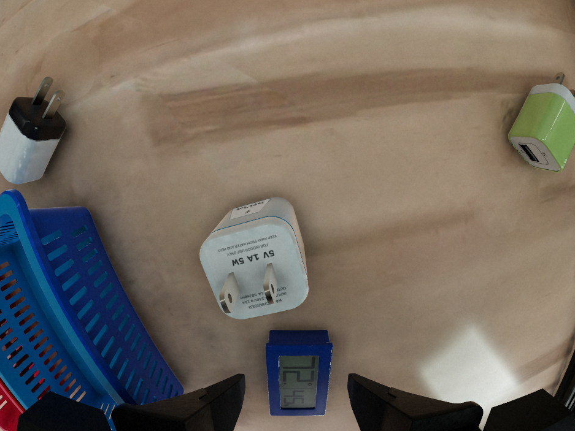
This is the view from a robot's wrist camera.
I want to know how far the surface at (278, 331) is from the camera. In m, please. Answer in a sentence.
From the look of it, the surface at (278, 331) is 0.143 m from the camera.
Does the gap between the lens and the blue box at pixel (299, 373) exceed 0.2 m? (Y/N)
N.
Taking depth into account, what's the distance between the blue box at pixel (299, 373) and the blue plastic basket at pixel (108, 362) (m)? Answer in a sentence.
From the blue box at pixel (299, 373) to the blue plastic basket at pixel (108, 362) it is 0.093 m.
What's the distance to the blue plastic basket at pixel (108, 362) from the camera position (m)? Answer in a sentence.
Looking through the camera, the blue plastic basket at pixel (108, 362) is about 0.101 m away.
